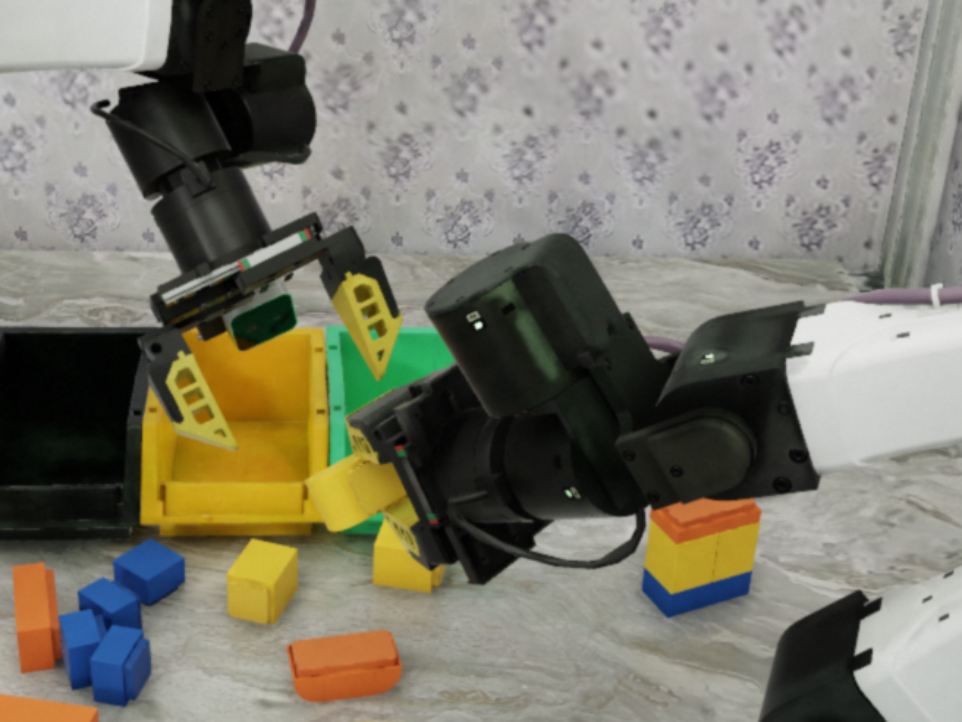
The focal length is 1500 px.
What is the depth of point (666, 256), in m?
1.457
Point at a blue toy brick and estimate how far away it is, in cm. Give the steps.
Pixel: (153, 561)
Endpoints: (128, 551), (175, 591)
Size in pixels = √((175 - 128)² + (591 - 551)²) = 62 px
True size ≈ 3.9 cm
Distance = focal length × true size / size in pixels = 1500 × 3.9 / 62 = 94.4 cm
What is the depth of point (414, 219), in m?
1.416
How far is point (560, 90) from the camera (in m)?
1.371
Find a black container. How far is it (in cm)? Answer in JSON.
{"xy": [49, 457], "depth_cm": 108.2}
